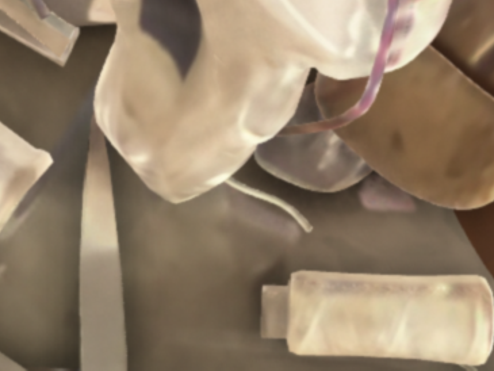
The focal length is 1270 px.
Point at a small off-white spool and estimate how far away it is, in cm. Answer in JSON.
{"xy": [328, 328], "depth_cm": 43.4}
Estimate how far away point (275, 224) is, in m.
0.467
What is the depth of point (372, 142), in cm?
45.3
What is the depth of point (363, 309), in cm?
43.5
